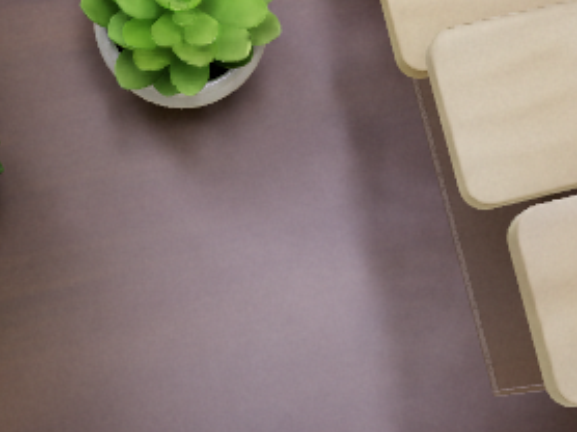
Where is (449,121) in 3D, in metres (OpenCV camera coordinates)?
(0.046, -0.027, 0.441)

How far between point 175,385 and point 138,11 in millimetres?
138

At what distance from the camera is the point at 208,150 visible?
582 millimetres

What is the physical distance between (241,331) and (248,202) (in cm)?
4.9

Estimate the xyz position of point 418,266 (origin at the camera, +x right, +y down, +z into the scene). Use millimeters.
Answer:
(49, 19, 581)

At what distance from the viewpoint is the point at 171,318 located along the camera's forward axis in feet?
1.88

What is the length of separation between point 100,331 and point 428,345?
12.3 cm

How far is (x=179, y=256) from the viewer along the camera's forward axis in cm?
57.5

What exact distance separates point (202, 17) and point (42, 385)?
0.482 ft

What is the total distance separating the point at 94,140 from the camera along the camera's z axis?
579 millimetres

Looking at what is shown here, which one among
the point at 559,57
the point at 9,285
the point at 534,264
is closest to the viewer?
the point at 534,264

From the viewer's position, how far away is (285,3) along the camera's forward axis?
592 mm

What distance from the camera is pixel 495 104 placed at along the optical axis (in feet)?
1.45

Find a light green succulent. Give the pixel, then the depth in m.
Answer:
(150,19), 0.536 m

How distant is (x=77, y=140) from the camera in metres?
0.58

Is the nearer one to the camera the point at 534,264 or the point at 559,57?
the point at 534,264

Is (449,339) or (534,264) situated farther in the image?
(449,339)

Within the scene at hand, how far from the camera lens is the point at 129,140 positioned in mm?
580
